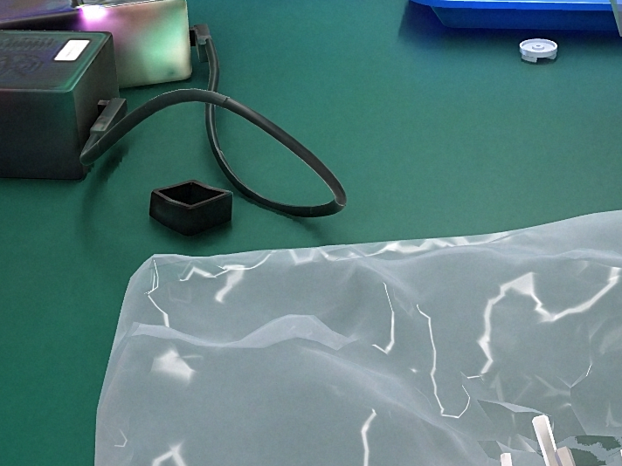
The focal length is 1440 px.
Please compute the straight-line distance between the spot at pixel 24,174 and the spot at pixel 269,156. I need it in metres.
0.116 metres

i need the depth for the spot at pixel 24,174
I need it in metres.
0.675 metres

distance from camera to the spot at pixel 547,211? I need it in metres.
0.631 metres

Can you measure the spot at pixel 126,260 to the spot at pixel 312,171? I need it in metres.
0.111 metres

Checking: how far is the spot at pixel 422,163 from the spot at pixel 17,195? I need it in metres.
0.189 metres

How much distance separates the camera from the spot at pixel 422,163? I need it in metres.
0.677 metres

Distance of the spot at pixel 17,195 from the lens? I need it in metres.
0.663 metres

